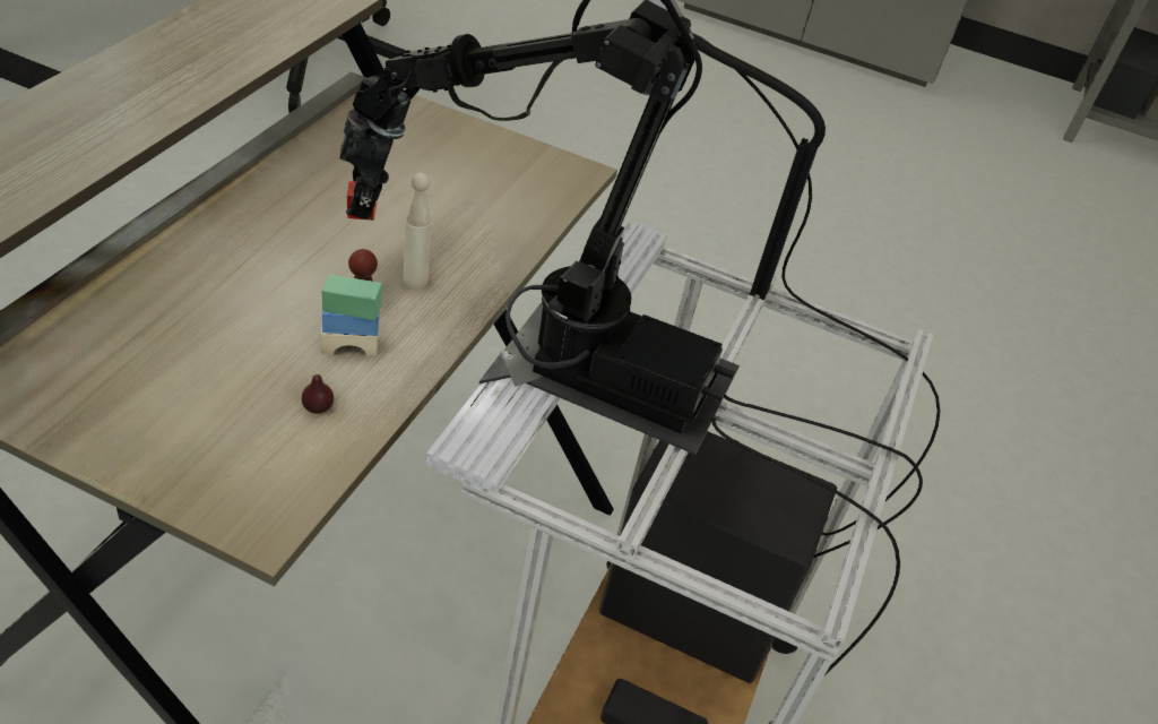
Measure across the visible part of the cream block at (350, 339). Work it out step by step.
True span ~ 5.9 cm
Edge pixels: (321, 338), (377, 340)
Apparent span = sqrt((377 - 321)**2 + (340 - 338)**2) = 56 px
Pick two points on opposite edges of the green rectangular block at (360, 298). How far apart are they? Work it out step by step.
True span ~ 6.4 cm
Edge pixels: (321, 292), (382, 302)
Apparent span = sqrt((382 - 321)**2 + (302 - 292)**2) = 62 px
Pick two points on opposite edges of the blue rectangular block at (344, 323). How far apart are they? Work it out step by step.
True span ~ 5.9 cm
Edge pixels: (322, 323), (378, 323)
Apparent span = 378 - 322 = 56 px
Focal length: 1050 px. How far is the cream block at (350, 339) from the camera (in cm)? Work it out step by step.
Depth = focal length * true span / apparent span = 1050 * 5.9 / 56 = 110.6 cm
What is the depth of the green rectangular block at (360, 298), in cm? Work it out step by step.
Depth = focal length * true span / apparent span = 1050 * 6.4 / 62 = 108.4 cm
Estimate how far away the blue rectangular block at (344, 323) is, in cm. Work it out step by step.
Depth = focal length * true span / apparent span = 1050 * 5.9 / 56 = 110.6 cm
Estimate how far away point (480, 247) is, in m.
1.33
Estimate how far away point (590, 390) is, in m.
1.15
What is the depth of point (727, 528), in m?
1.37
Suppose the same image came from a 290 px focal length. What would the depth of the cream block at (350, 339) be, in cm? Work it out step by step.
Depth = focal length * true span / apparent span = 290 * 5.9 / 56 = 30.6 cm
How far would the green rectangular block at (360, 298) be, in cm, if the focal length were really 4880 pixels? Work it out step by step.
Depth = focal length * true span / apparent span = 4880 * 6.4 / 62 = 503.7 cm
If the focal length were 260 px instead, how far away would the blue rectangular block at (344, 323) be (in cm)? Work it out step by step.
Depth = focal length * true span / apparent span = 260 * 5.9 / 56 = 27.4 cm
